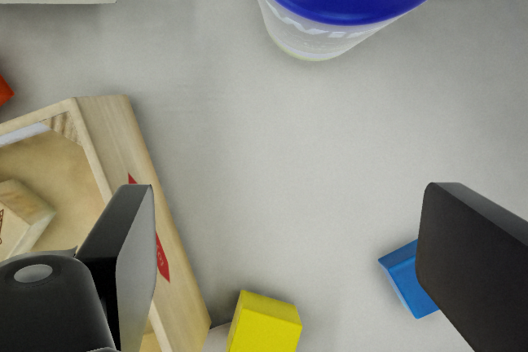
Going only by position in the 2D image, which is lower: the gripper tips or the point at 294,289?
The point at 294,289.
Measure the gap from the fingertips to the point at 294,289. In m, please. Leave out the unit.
0.160
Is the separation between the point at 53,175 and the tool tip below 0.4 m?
Yep.
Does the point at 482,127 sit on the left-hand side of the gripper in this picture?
Nope.
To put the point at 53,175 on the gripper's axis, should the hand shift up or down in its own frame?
down
